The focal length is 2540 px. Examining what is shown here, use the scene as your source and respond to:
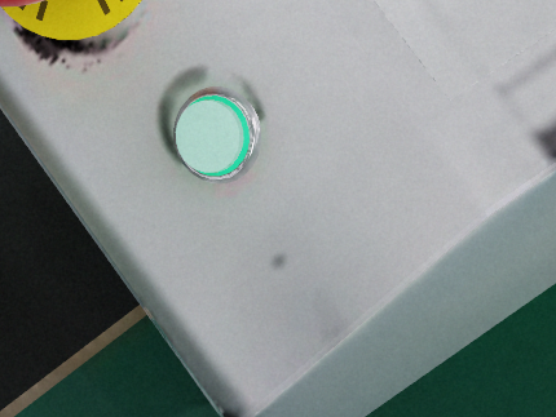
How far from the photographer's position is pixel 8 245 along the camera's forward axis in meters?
1.360

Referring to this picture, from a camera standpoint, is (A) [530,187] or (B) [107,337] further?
(B) [107,337]

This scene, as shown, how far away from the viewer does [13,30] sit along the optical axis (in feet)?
1.586

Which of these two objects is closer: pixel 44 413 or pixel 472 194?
pixel 472 194

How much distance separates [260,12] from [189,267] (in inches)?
1.96

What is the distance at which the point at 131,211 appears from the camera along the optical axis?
0.475 meters

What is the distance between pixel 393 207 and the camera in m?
0.451

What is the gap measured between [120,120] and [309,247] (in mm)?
45

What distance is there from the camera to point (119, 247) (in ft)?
1.565

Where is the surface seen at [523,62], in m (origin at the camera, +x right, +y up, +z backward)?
(0.044, 0.026, -0.451)

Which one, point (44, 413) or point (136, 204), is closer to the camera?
point (136, 204)

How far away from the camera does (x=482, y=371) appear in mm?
580

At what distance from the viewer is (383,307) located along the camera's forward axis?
1.496ft

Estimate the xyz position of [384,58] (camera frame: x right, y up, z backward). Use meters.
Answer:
(0.019, 0.027, -0.451)

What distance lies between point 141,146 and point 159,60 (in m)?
0.017

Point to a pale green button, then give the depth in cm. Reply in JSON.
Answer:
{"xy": [197, 134], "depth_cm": 46.2}

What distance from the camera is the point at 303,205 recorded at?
45.9 cm

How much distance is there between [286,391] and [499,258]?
0.053 m
